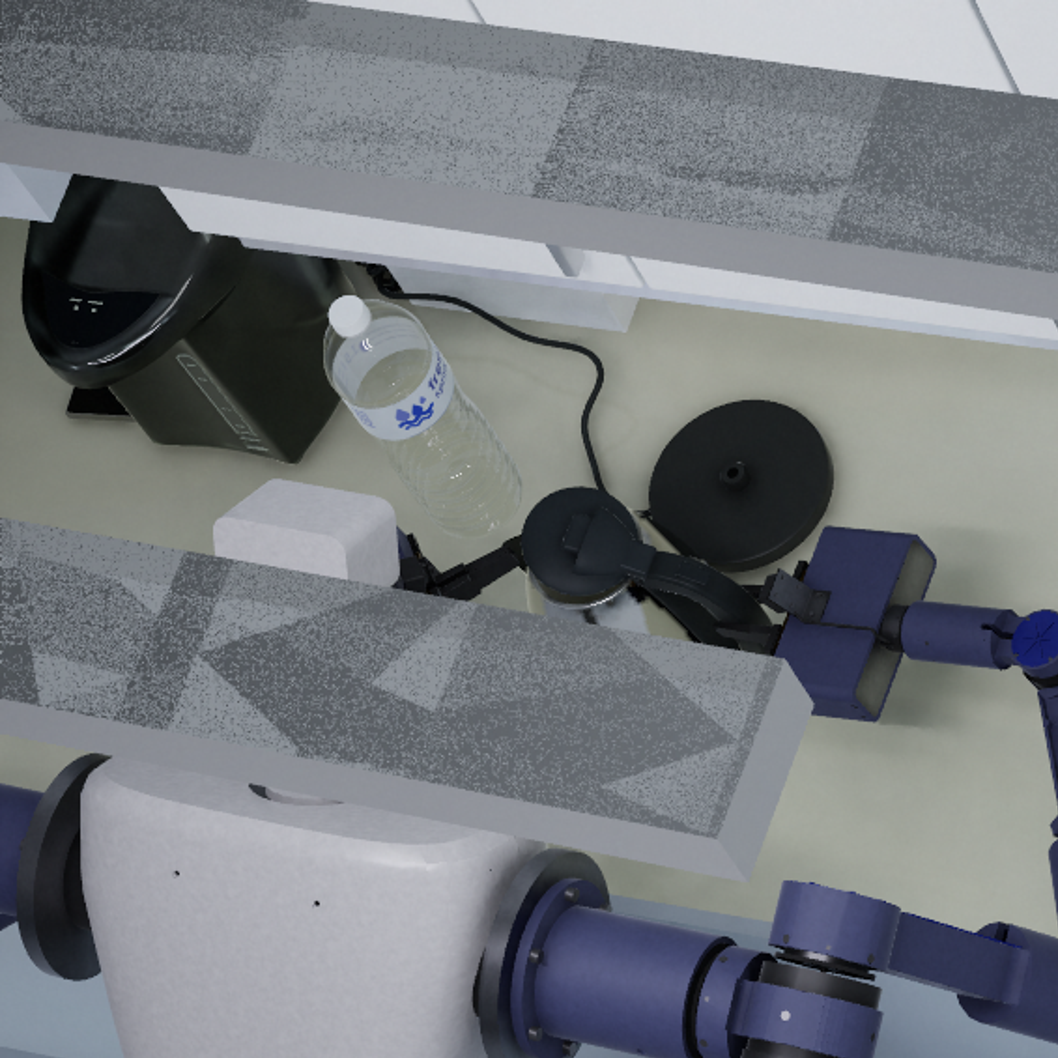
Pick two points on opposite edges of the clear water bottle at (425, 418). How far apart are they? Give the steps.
Physical size: about 8.1 cm
Opposite edges: (382, 448), (463, 393)
Size in the image = sqrt((463 - 382)^2 + (448 - 393)^2) = 98 px
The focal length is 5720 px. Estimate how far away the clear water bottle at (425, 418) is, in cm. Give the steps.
Depth = focal length * physical size / size in the image = 5720 * 8.1 / 98 = 472.8 cm
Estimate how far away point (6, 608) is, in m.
2.721
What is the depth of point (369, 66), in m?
2.814
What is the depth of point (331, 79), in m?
2.817
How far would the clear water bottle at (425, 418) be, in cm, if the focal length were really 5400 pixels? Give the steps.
Depth = focal length * physical size / size in the image = 5400 * 8.1 / 98 = 446.3 cm
